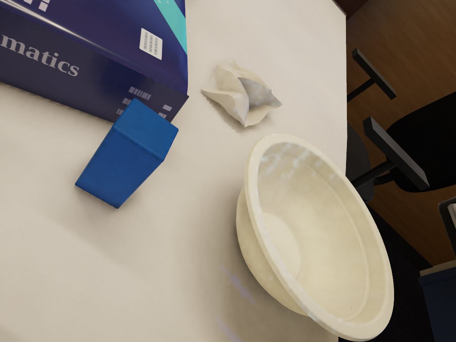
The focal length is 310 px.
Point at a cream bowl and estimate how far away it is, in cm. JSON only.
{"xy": [299, 201], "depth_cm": 29.5}
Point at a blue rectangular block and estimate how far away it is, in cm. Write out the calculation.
Pixel: (143, 131)
Endpoints: (102, 140), (152, 172)
Apparent span = √((152 - 102)² + (172 - 140)²) = 59 px
Actual span ≈ 2.9 cm
Distance from the camera = focal length × actual span / apparent span = 310 × 2.9 / 59 = 15.2 cm
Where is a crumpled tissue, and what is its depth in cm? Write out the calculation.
Pixel: (239, 85)
Endpoints: (214, 70), (266, 113)
Apparent span = √((266 - 214)² + (113 - 70)²) = 67 px
Actual span ≈ 7.7 cm
Distance from the camera = focal length × actual span / apparent span = 310 × 7.7 / 67 = 35.6 cm
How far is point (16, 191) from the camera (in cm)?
16.2
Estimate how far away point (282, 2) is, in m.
0.722
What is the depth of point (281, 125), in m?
0.394
